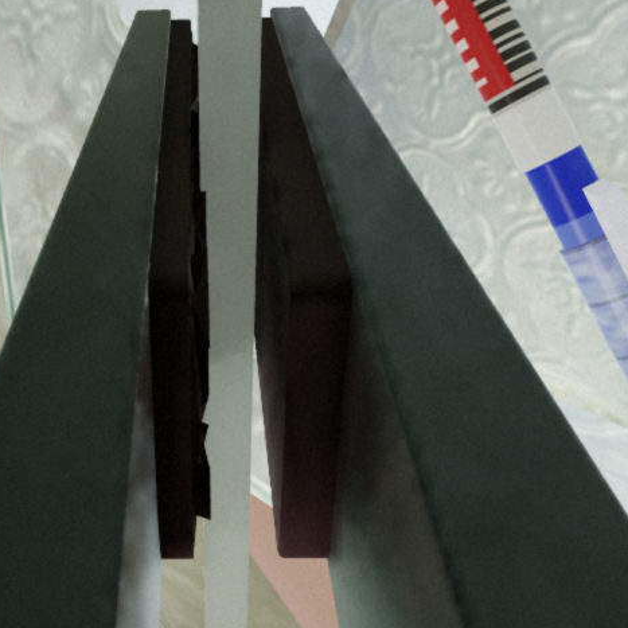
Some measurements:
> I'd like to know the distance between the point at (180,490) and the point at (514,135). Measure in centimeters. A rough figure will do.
Approximately 11 cm
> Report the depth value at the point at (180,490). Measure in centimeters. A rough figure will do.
Approximately 5 cm
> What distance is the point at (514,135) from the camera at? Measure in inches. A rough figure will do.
Approximately 6 in
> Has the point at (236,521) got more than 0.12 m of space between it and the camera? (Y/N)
N
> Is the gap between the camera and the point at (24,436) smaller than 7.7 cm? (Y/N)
Y
